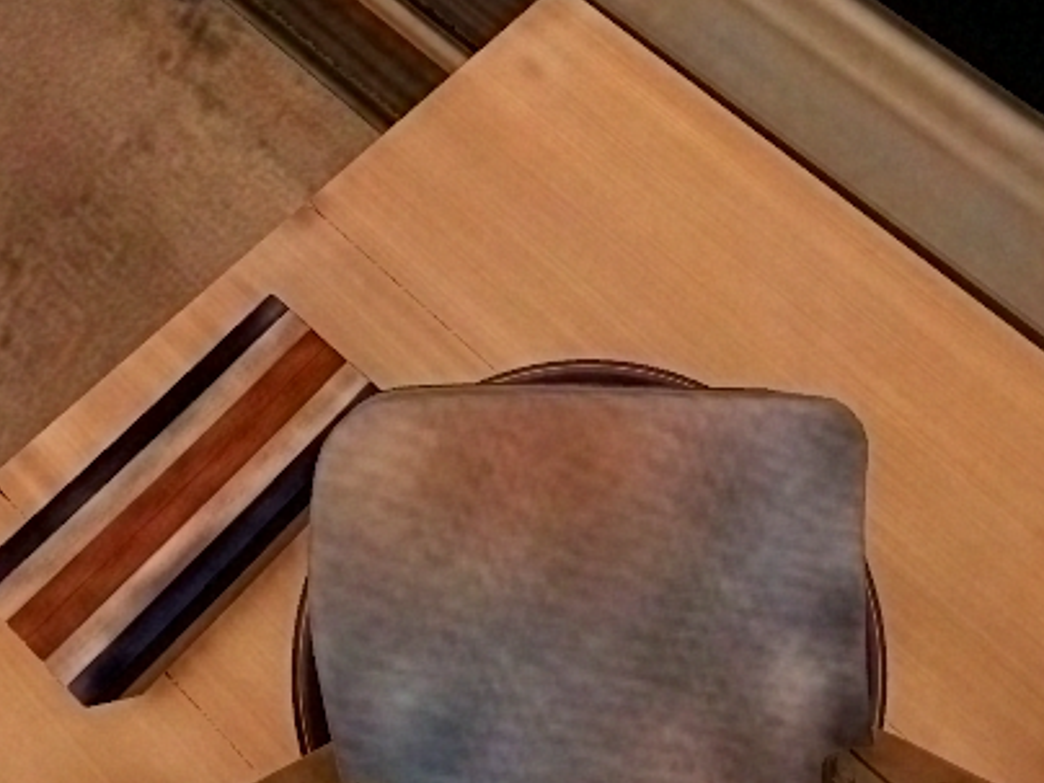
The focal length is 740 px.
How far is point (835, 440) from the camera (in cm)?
8.9
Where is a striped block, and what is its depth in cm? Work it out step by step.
Pixel: (254, 461)
Endpoints: (122, 431), (258, 577)
Apparent size = √((258 − 122)² + (577 − 431)²) = 200 px
Physical size ≈ 6.4 cm
Distance = focal length × physical size / apparent size = 740 × 6.4 / 200 = 23.7 cm
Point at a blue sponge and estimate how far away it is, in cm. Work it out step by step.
Pixel: (528, 724)
Endpoints: (313, 636), (865, 636)
Apparent size = 865 − 313 = 552 px
Physical size ≈ 6.5 cm
Distance = focal length × physical size / apparent size = 740 × 6.5 / 552 = 8.7 cm
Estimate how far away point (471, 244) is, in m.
0.292
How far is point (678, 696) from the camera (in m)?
0.088
